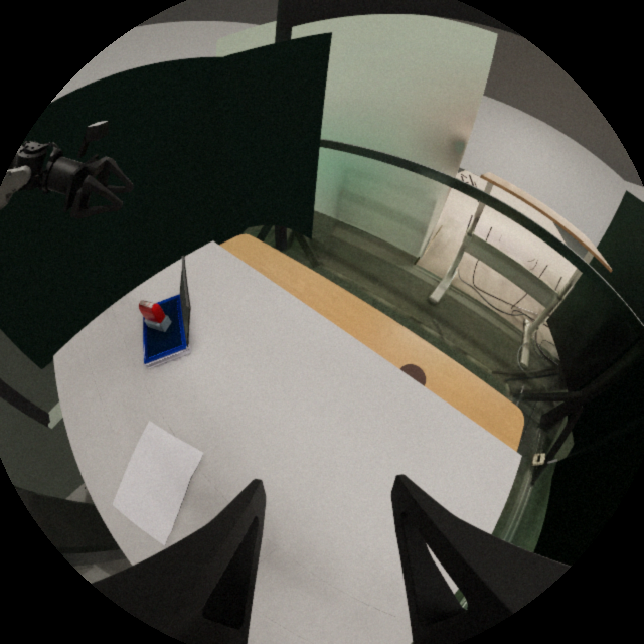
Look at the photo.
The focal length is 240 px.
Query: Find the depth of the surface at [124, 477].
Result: Roughly 20.2 centimeters from the viewpoint.
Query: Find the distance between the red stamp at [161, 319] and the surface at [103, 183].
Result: They're about 28.1 centimeters apart.
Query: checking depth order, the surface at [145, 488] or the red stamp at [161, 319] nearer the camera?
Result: That's the surface at [145, 488].
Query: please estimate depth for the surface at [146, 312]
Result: The surface at [146, 312] sits about 31.6 centimeters away.
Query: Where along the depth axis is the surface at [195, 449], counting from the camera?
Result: Roughly 25.3 centimeters.
